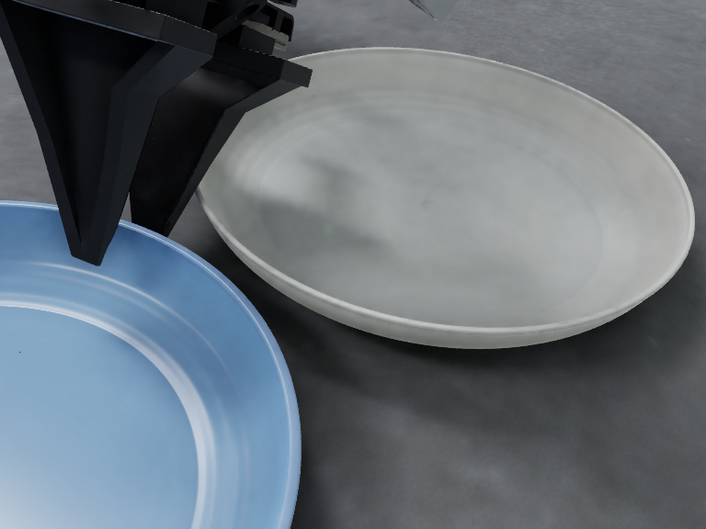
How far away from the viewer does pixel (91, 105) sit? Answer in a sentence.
The camera is 225mm from pixel (91, 105).
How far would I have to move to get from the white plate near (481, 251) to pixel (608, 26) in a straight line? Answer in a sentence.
My estimate is 283mm.
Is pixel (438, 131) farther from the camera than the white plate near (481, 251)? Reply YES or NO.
YES.
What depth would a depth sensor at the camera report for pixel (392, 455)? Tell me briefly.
230mm, roughly.
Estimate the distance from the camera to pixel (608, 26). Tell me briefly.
Approximately 509mm.
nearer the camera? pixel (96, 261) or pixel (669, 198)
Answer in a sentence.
Pixel (96, 261) is nearer the lens.
